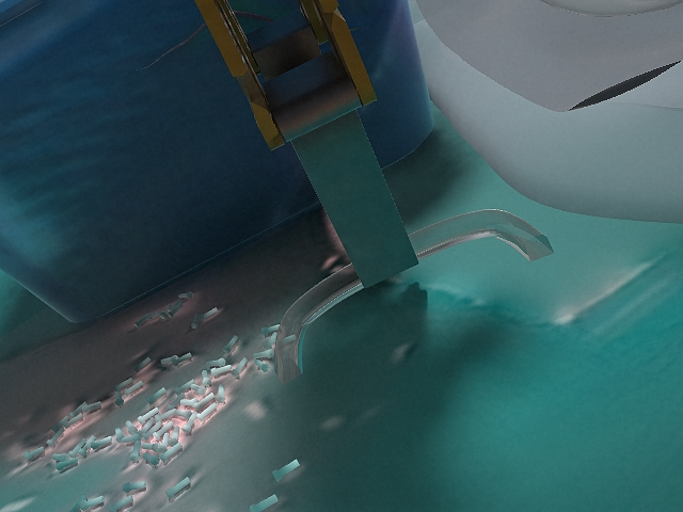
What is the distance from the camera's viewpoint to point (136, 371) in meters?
0.276

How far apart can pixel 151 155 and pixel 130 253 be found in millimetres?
56

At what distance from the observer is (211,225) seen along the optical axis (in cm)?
31.9

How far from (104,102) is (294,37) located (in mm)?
100

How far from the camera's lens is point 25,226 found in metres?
0.296

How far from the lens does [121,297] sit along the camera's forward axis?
13.03 inches

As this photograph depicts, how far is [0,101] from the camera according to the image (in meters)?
0.261

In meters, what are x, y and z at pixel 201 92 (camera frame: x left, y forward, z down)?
(0.062, 0.278, -0.072)

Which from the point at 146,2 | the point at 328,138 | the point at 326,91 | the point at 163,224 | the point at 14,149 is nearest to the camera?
the point at 326,91

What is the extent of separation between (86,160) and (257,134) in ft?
0.253

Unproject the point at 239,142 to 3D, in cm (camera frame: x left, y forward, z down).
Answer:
(4.8, 29.6, -5.3)

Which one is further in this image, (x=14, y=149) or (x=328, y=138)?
(x=14, y=149)

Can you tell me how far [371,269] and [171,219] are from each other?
5.12 inches

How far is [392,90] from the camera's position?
0.990 feet

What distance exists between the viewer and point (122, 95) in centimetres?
27.1

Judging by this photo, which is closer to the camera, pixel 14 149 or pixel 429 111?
pixel 14 149

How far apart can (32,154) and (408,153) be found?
175 mm

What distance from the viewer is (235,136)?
0.965ft

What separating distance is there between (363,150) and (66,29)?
14.0 centimetres

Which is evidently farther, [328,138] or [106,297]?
[106,297]

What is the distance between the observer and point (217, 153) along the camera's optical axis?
0.297m

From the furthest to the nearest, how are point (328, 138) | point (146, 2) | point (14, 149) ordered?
1. point (14, 149)
2. point (146, 2)
3. point (328, 138)

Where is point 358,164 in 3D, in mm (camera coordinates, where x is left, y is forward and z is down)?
(-5, 199, -29)
